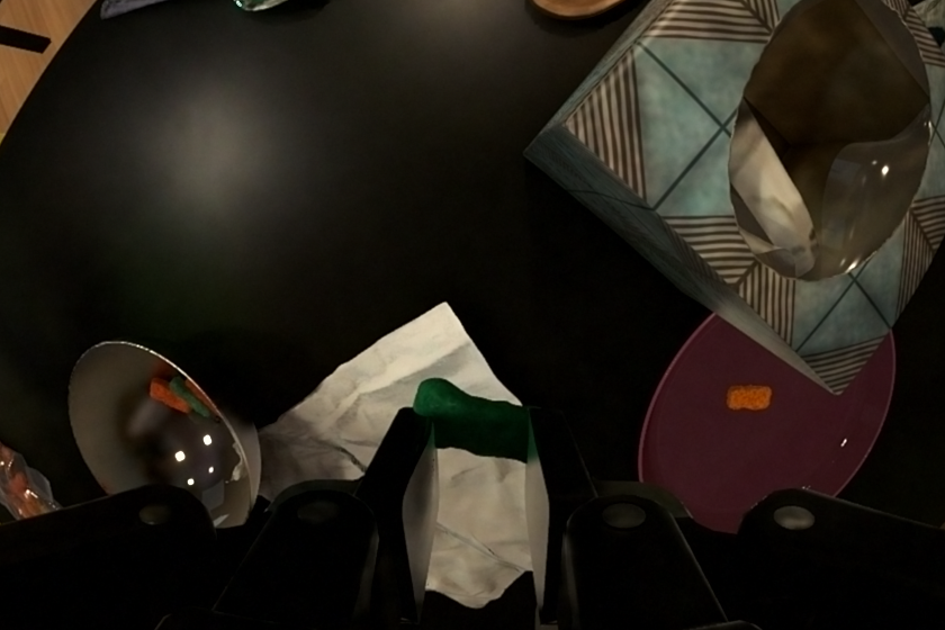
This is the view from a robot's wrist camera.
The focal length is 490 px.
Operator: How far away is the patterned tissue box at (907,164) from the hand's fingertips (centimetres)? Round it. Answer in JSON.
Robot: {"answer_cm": 14}
